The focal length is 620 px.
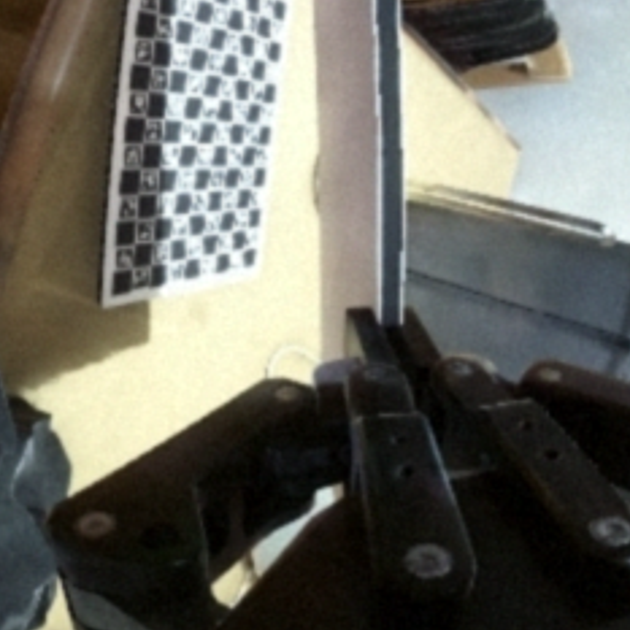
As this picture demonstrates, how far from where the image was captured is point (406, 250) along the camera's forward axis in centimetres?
76.2

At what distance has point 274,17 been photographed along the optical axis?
523 mm

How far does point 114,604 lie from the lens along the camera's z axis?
3.05 inches

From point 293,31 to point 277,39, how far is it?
0.04 m

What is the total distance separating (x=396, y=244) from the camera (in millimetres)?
149

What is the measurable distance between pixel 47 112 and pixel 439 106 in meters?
0.57

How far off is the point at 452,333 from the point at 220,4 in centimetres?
43.0

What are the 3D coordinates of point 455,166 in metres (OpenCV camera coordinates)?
(0.215, -0.218, 0.906)

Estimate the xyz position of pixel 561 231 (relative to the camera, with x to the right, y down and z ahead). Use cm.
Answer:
(23.9, -7.4, 56.8)

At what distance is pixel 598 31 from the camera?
3.387 feet

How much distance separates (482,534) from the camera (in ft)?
0.27

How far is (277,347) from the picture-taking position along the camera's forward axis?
0.70 metres

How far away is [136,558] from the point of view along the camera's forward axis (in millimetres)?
75

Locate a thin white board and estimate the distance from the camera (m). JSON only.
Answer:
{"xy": [379, 225], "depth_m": 0.147}
